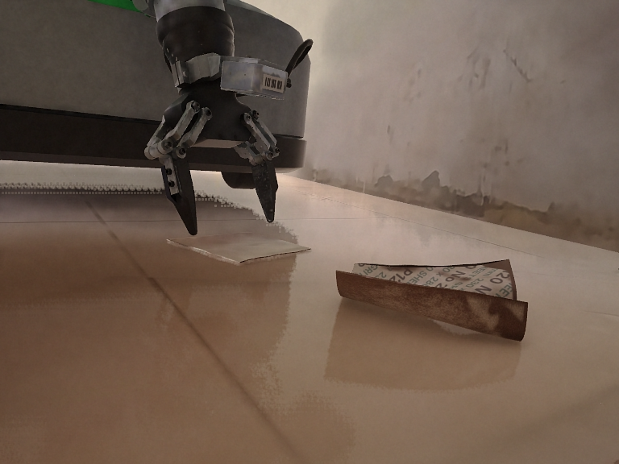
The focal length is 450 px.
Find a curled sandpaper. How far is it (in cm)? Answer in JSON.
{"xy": [489, 291], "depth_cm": 26.7}
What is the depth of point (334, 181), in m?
1.072
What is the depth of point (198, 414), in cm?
15.7
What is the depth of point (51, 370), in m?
0.174
